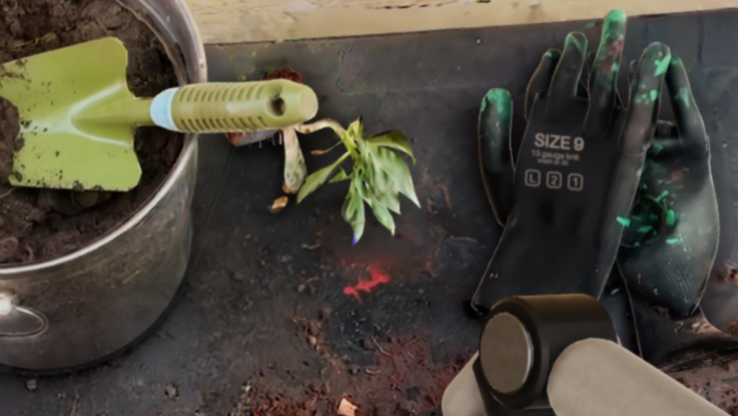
Question: Estimate the distance between the camera and the small plant at (390, 175).
Answer: 195cm

Question: What distance separates the green trowel at (90, 140) from the camera?
Answer: 182cm

Question: Camera distance of the spot at (299, 135)?
Answer: 202cm

Question: In this picture, how far from the camera is the glove at (592, 170)?
Answer: 195cm

